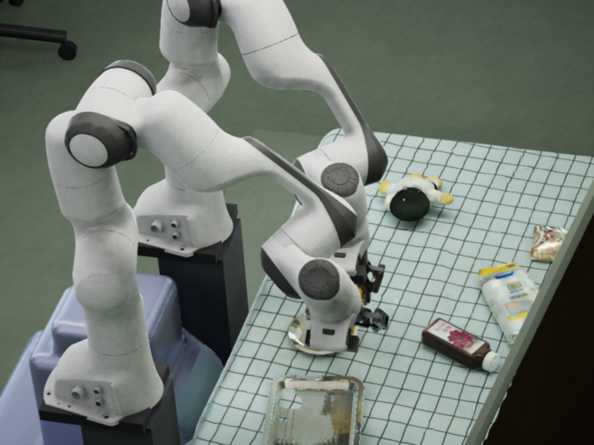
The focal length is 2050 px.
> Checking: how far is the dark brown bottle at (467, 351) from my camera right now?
The distance between the lens and the dark brown bottle at (467, 351) is 12.7 ft.
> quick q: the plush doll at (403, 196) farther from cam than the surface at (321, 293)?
yep
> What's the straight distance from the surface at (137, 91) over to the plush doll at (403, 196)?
Straight-line distance, the surface at (137, 91) to the plush doll at (403, 196): 3.0 ft.
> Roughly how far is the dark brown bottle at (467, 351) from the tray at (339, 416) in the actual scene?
The straight-line distance between the dark brown bottle at (467, 351) and the tray at (339, 416) is 0.9 ft.
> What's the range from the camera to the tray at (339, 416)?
The range from the camera to the tray at (339, 416) is 12.5 ft.
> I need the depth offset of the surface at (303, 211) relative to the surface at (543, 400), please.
From the camera, the surface at (303, 211) is more distant than the surface at (543, 400) by 2.9 ft.
